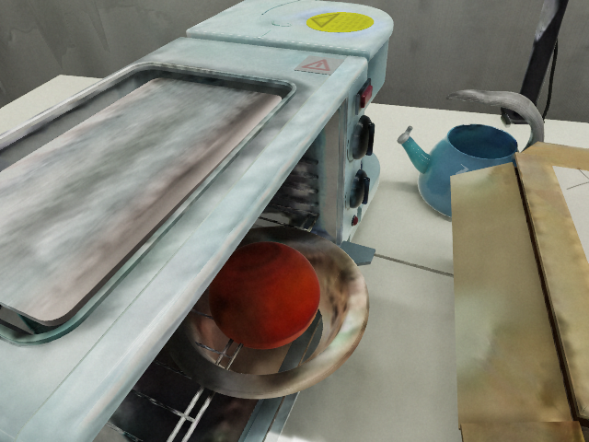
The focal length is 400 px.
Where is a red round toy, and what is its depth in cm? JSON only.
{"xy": [245, 295], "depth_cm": 26.4}
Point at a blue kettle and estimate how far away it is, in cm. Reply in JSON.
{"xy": [494, 145], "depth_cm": 50.5}
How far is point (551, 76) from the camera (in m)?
0.598
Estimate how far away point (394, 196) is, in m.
0.510
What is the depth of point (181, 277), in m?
0.159
